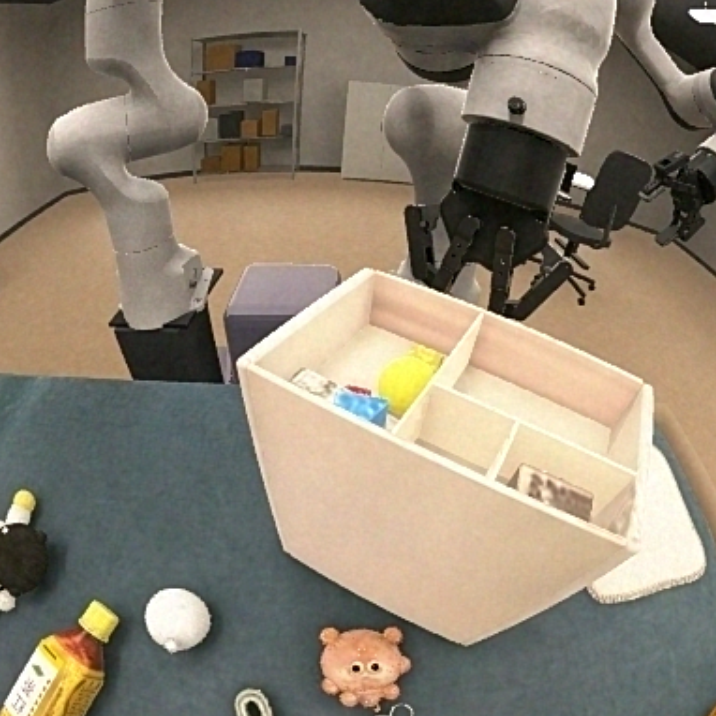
Report the depth value at the plush animal keychain @ (370, 664).

approx. 8.8 in

What's the length of the vector from pixel (527, 128) to the tea bottle @ (55, 664)?

approx. 20.7 in

Which is farther from the spot the photo was taken from, pixel (362, 679) or pixel (417, 636)?

pixel (417, 636)

Please estimate how far the plush animal keychain @ (370, 664) lies from the white pompom @ (188, 626).

approx. 5.9 in

How far is the tea bottle @ (55, 664) from where the picture was taken?

approx. 6.6 in

What's the range from the camera to the white pompom @ (188, 626)?

approx. 9.2 in

How much larger is the depth of pixel (368, 308) than that of pixel (527, 128)?

approx. 3.5 in

What's the range from the camera to pixel (190, 713)?

approx. 8.0 in

